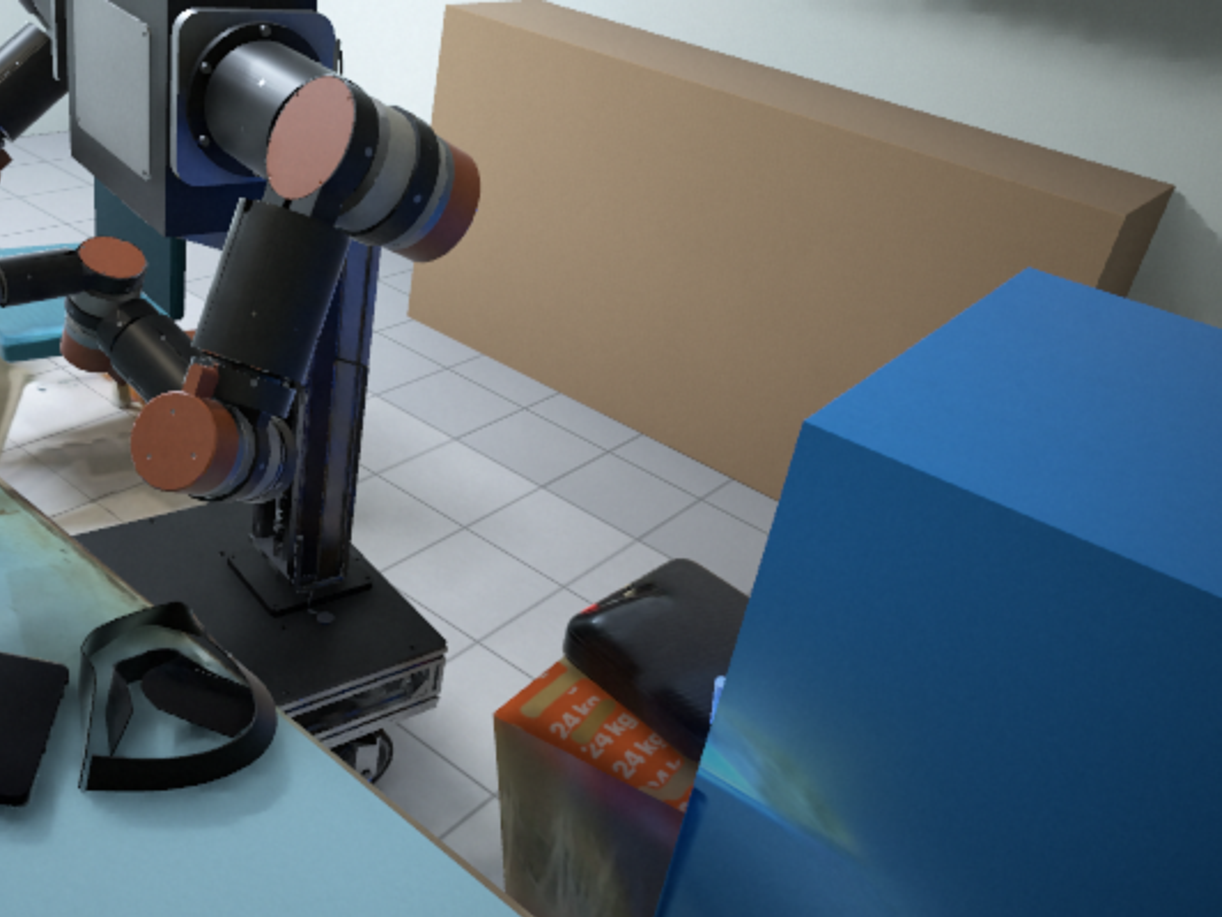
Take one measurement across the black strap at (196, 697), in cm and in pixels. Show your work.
Physical size ~ 15.5 cm
Edge pixels: (78, 697), (270, 697)
Size in pixels = 270 - 78 = 192 px
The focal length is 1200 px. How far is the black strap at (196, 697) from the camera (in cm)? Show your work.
Depth = focal length * physical size / size in pixels = 1200 * 15.5 / 192 = 96.9 cm
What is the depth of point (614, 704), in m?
1.732
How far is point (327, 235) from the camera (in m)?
1.071
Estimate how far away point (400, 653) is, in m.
1.869
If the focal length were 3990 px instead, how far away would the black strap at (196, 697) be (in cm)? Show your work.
Depth = focal length * physical size / size in pixels = 3990 * 15.5 / 192 = 322.1 cm
